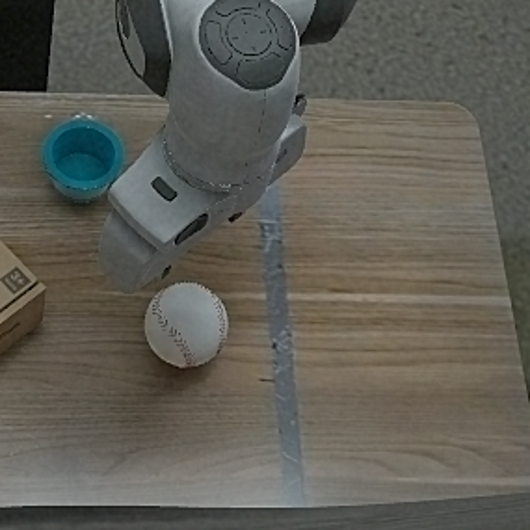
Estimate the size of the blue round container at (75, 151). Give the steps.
Physical size ≈ 7.5 cm
Edges: (55, 189), (106, 126)
Size in the image = √((106 - 55)² + (189 - 126)²) = 81 px
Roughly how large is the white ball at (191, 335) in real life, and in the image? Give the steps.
Physical size ≈ 7.2 cm
Edges: (167, 286), (205, 362)
Size in the image = √((205 - 167)² + (362 - 286)²) = 85 px
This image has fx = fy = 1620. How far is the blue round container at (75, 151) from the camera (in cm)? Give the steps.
Distance from the camera = focal length × physical size / size in the image = 1620 × 7.5 / 81 = 150.0 cm
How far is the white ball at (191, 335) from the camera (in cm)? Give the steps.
Distance from the camera = focal length × physical size / size in the image = 1620 × 7.2 / 85 = 137.2 cm
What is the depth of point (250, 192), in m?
1.205
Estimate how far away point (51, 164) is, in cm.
147.9
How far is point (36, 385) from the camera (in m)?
1.401
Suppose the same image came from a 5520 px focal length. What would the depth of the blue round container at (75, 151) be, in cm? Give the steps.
Distance from the camera = focal length × physical size / size in the image = 5520 × 7.5 / 81 = 511.1 cm
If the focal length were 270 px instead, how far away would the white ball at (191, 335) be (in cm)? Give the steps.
Distance from the camera = focal length × physical size / size in the image = 270 × 7.2 / 85 = 22.9 cm
